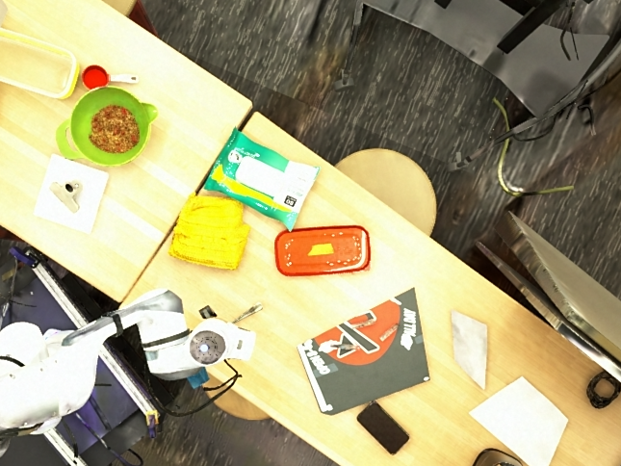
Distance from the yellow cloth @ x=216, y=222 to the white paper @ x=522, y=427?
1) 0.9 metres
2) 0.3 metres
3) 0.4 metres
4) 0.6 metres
1) 0.9 metres
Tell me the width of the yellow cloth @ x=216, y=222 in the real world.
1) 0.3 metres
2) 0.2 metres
2) 0.2 metres
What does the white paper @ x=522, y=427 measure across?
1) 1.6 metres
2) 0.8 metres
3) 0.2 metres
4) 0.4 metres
3) 0.2 metres
